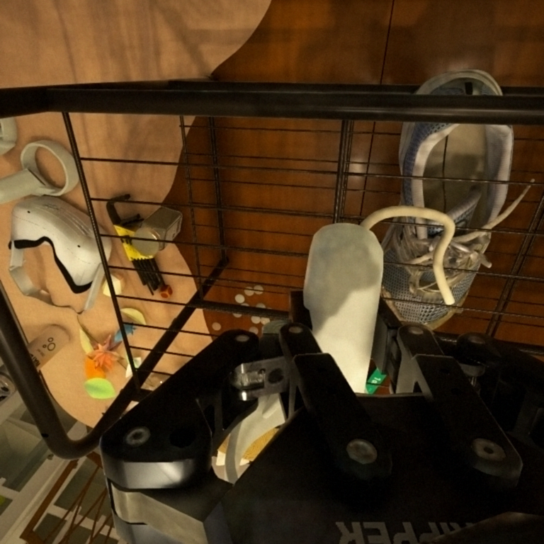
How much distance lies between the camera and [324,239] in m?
0.137

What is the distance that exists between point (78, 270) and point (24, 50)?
0.349 meters

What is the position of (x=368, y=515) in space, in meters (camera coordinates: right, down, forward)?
(0.017, 0.043, 0.063)

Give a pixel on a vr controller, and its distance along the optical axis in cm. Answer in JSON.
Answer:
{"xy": [25, 182], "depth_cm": 57.5}

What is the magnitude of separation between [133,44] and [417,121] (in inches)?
18.81

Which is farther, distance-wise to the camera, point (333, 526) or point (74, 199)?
point (74, 199)

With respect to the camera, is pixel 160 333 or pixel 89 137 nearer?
pixel 89 137

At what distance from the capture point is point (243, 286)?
67.2 centimetres

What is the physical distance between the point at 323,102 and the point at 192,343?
66.1cm

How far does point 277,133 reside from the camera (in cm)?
52.1

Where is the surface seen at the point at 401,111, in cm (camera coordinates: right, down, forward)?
(7.0, -8.6, 19.1)

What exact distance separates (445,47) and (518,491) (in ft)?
1.655

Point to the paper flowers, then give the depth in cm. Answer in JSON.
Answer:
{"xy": [95, 350], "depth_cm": 78.1}

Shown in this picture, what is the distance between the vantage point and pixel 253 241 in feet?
2.035

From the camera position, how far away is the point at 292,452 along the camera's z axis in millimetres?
77

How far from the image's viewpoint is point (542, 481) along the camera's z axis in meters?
0.071

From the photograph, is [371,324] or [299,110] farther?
[299,110]

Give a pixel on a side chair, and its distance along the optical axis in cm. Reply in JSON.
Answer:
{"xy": [34, 539], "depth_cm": 142.6}

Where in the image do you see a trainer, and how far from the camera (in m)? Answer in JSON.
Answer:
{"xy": [457, 248], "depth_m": 0.280}

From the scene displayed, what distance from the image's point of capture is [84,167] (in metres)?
0.620

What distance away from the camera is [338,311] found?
0.457 feet

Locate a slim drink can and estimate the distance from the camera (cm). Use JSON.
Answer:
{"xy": [47, 350], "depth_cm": 79.2}

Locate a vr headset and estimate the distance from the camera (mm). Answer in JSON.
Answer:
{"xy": [79, 251], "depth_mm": 599}
